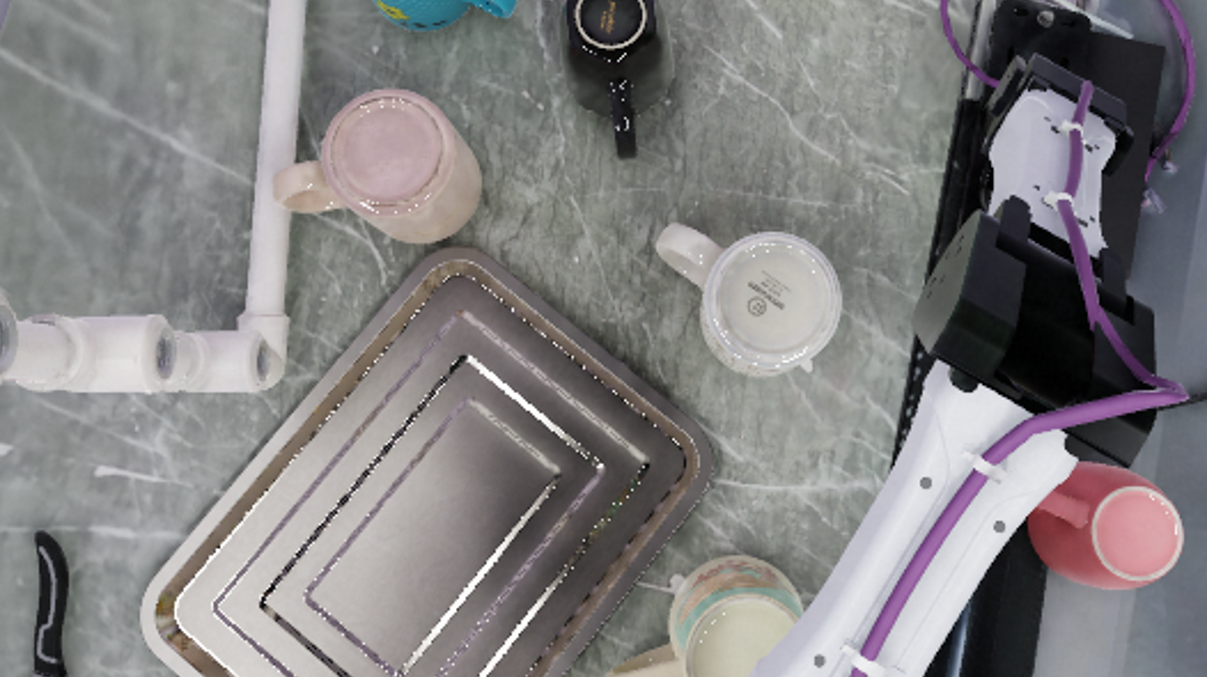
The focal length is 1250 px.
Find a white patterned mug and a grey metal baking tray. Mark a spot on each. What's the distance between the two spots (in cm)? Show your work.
White patterned mug: at (795, 304), depth ≈ 79.1 cm
Grey metal baking tray: at (512, 494), depth ≈ 87.5 cm
Offset in the image plane ≈ 23.7 cm
Depth offset = 87.5 - 79.1 = 8.4 cm
Total distance = √(offset in the image plane² + depth offset²) = √(23.7² + 8.4²) = 25.1 cm
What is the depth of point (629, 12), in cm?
82.8
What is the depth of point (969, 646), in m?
0.866
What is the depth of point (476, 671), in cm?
85.3
